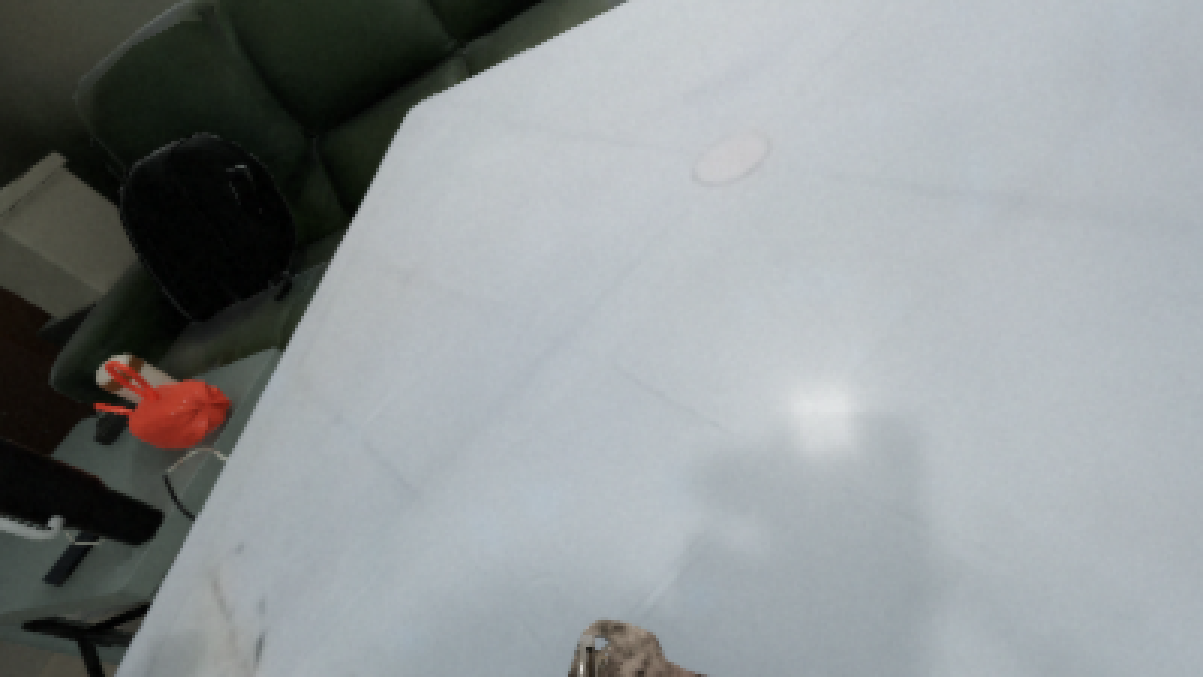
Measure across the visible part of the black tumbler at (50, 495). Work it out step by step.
Physical span ≈ 11.8 cm
Opposite edges: (34, 537), (64, 463)
Apparent span = √((64 - 34)² + (537 - 463)²) = 80 px
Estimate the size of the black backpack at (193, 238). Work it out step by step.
Physical span ≈ 43.7 cm
Opposite edges: (141, 264), (282, 194)
Apparent span = √((282 - 141)² + (264 - 194)²) = 157 px
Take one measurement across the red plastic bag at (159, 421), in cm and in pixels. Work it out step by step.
Physical span ≈ 11.7 cm
Opposite edges: (154, 445), (168, 385)
Apparent span = √((168 - 154)² + (445 - 385)²) = 62 px
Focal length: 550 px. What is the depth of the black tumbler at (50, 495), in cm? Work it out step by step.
Depth = focal length × physical span / apparent span = 550 × 11.8 / 80 = 81.1 cm
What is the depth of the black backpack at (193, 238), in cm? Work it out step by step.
Depth = focal length × physical span / apparent span = 550 × 43.7 / 157 = 153.1 cm
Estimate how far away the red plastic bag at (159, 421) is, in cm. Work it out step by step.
Depth = focal length × physical span / apparent span = 550 × 11.7 / 62 = 103.8 cm
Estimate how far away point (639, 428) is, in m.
0.254
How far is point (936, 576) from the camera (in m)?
0.171
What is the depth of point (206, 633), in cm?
29.9
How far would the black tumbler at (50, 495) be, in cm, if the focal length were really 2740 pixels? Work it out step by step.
Depth = focal length × physical span / apparent span = 2740 × 11.8 / 80 = 404.2 cm
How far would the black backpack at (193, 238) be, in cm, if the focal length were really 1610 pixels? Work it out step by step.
Depth = focal length × physical span / apparent span = 1610 × 43.7 / 157 = 448.1 cm
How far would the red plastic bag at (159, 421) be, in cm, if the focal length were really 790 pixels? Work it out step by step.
Depth = focal length × physical span / apparent span = 790 × 11.7 / 62 = 149.1 cm
